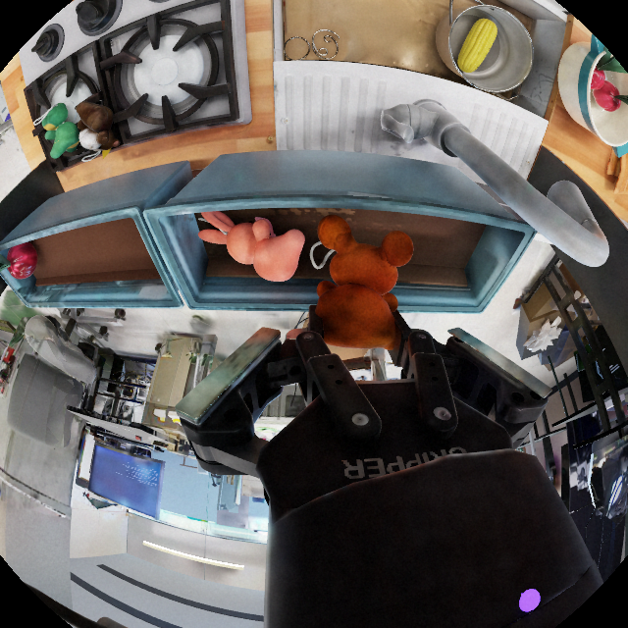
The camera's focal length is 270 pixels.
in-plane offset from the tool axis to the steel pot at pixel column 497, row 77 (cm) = right 23; up 28
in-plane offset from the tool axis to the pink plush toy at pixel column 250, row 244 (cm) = left 7; up 4
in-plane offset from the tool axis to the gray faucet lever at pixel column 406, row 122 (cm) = right 6; up 14
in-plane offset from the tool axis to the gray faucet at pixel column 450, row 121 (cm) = right 9; up 15
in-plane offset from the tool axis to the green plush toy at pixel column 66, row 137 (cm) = left 29; up 18
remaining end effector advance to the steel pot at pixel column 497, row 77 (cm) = 17
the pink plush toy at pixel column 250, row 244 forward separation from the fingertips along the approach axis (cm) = 3
